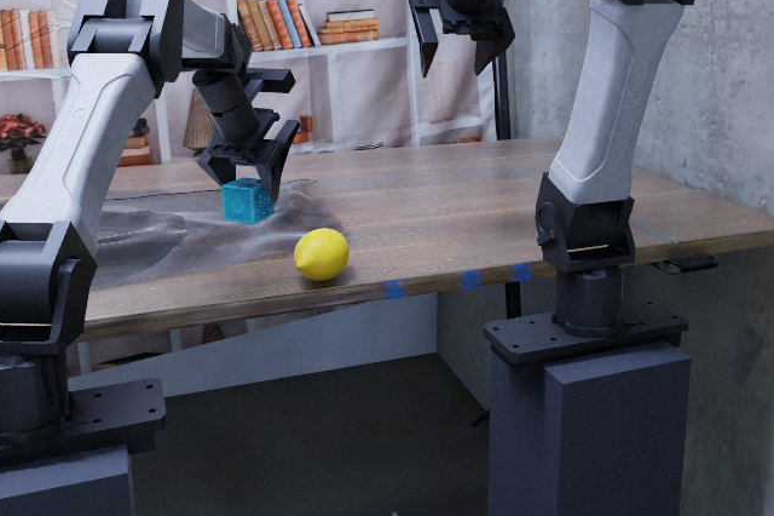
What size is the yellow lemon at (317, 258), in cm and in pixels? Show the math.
True size ≈ 6.5 cm
Edges: (302, 274), (341, 235)
Size in pixels = sqrt((341 - 302)^2 + (274 - 235)^2) = 55 px
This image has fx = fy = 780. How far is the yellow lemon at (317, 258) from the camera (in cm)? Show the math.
Distance = focal length * true size / size in pixels = 780 * 6.5 / 55 = 92.2 cm
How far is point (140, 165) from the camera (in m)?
1.518
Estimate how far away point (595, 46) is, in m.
0.684
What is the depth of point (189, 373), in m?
2.372
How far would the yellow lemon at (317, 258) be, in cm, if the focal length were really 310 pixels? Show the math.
Distance = focal length * true size / size in pixels = 310 * 6.5 / 55 = 36.6 cm
